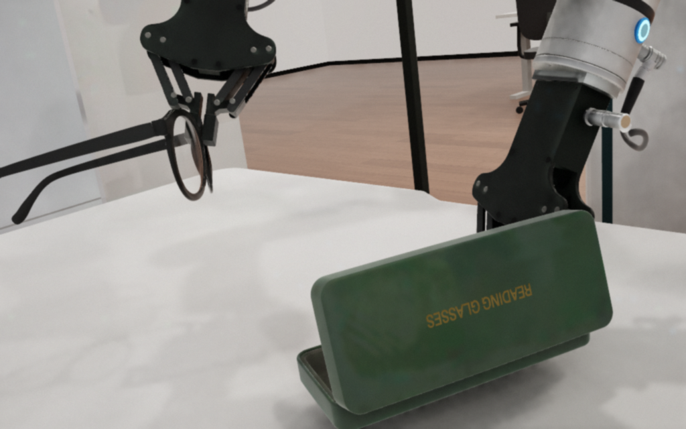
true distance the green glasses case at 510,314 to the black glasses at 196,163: 21.1 cm
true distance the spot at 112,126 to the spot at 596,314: 185.2 cm
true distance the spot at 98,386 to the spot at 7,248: 41.9 cm
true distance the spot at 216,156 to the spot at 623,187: 161.9 cm
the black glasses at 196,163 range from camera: 42.2 cm
